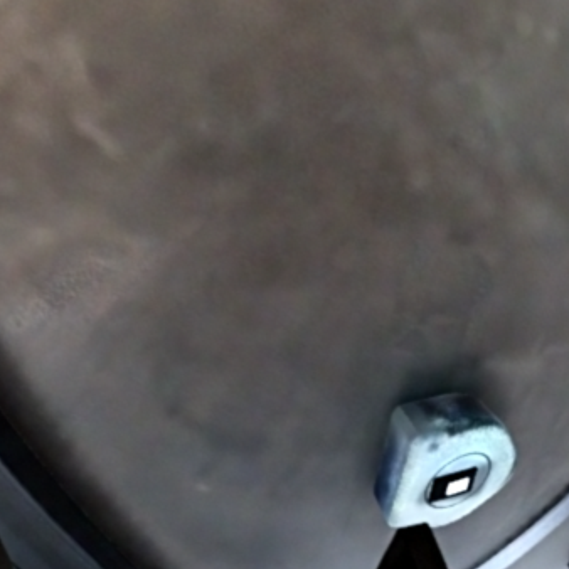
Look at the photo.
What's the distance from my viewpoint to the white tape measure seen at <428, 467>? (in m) 0.199 metres
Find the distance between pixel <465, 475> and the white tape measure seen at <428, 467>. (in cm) 2.2 centimetres
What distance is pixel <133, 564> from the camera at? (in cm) 22.4 centimetres
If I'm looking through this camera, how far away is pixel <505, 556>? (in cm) 29.4 centimetres
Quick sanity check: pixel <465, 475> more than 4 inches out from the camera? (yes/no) yes
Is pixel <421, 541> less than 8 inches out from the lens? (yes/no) yes
